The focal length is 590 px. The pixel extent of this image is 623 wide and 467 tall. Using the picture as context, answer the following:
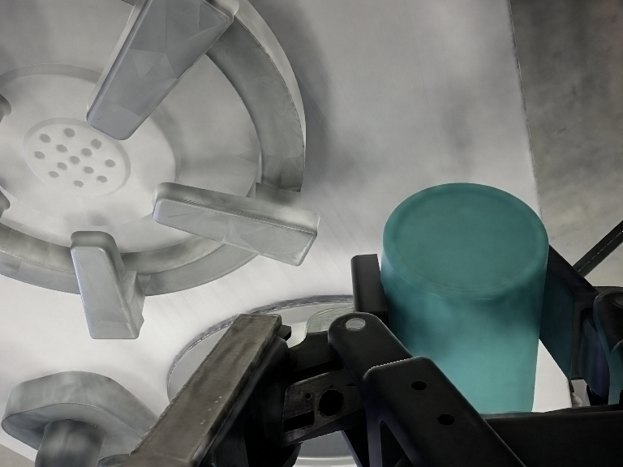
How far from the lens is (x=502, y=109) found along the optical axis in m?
0.175

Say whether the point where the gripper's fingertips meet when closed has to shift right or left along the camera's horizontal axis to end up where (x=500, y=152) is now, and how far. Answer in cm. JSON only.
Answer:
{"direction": "right", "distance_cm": 2.1}

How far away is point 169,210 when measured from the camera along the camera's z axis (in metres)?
0.167

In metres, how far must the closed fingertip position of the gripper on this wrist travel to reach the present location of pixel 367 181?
0.043

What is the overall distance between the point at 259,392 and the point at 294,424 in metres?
0.016

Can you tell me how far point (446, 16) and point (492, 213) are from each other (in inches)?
2.13

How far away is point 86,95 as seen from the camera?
0.153 m

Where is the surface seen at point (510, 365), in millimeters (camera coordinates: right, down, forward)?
(48, 32, 141)

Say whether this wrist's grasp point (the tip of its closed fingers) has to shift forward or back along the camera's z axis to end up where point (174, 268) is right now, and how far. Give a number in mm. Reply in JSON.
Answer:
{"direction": "forward", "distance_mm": 35}

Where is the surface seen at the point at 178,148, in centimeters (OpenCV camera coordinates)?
(-3.9, -2.5, 17.1)

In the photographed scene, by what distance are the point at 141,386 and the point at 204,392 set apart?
205mm

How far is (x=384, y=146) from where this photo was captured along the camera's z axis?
0.183 meters

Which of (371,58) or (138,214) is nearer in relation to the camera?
(371,58)

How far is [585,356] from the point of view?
130mm

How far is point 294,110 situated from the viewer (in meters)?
0.159

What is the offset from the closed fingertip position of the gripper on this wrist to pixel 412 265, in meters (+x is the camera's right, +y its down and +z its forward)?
(-0.016, -0.005, -0.038)

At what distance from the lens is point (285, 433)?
0.391 feet

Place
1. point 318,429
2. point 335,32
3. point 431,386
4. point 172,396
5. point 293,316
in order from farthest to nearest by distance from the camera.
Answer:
point 172,396 > point 293,316 > point 335,32 > point 318,429 > point 431,386

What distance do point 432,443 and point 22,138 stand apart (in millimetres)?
138

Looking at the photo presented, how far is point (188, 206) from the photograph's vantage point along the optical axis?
16.6cm

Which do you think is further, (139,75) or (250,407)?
(139,75)

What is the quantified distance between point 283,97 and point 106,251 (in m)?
0.073

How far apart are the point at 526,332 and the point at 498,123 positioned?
2.78 inches

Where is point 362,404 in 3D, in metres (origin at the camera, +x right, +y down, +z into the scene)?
(0.011, 0.036, 0.123)

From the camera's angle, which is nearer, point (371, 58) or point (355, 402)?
point (355, 402)

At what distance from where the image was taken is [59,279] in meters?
0.207

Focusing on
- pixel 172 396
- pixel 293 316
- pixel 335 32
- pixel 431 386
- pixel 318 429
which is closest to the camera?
pixel 431 386
